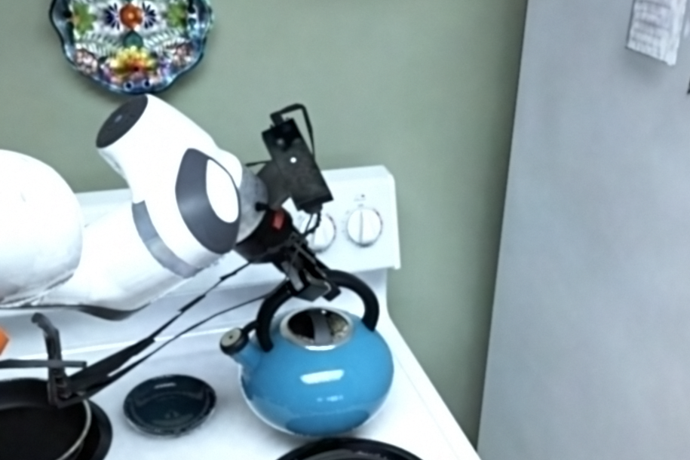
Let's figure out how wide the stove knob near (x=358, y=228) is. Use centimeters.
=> 5 centimetres.
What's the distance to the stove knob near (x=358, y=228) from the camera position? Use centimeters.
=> 133 centimetres.
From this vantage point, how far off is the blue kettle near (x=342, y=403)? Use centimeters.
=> 108 centimetres.
